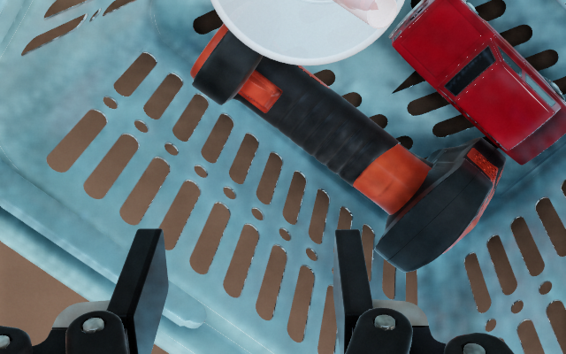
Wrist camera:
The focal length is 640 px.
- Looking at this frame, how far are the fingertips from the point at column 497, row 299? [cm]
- 23.8 cm.
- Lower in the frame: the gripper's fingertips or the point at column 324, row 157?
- The gripper's fingertips.
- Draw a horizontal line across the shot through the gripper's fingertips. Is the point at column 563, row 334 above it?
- No.
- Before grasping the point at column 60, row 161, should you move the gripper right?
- No.
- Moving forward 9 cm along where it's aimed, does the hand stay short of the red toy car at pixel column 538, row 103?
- Yes.
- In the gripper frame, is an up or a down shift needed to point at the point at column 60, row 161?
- Down.
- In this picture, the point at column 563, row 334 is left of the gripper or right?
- Right.
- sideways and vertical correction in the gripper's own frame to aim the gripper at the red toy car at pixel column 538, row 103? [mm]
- Right: 145 mm and down: 19 mm.
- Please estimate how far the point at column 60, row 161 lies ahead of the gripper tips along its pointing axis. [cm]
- 25.2 cm.
